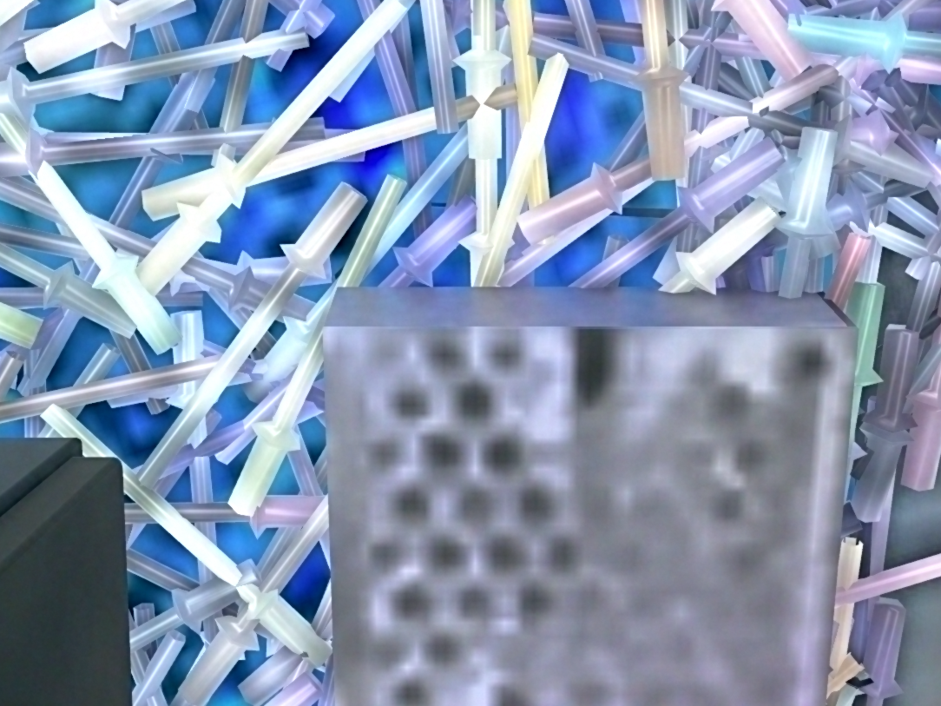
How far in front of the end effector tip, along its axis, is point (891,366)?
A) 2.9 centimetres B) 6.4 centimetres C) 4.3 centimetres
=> A) 2.9 centimetres
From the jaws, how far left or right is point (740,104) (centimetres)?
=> right 1.3 centimetres
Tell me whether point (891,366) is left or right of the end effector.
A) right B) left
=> A) right
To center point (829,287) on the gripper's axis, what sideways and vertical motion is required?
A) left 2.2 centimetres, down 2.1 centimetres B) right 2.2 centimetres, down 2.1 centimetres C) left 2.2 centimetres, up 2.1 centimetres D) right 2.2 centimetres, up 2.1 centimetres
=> D) right 2.2 centimetres, up 2.1 centimetres
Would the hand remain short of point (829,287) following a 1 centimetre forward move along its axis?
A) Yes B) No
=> A) Yes
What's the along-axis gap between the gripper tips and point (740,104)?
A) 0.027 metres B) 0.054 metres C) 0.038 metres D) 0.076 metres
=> A) 0.027 metres
